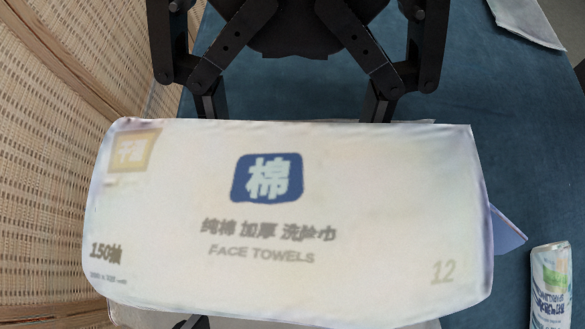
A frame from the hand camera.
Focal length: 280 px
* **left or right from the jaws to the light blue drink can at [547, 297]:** right
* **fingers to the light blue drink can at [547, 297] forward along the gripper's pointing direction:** 5.1 centimetres
